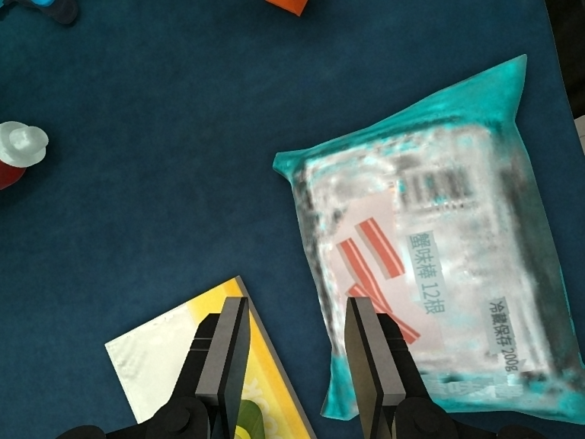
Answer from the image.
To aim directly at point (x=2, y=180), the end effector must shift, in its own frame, down.
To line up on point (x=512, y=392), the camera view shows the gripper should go down.
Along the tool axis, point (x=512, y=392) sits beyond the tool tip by 53 mm.
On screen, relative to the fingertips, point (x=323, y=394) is lower.
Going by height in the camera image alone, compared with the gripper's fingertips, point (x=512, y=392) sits lower.
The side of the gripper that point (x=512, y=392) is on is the right.
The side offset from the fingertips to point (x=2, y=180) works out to 273 mm to the left.
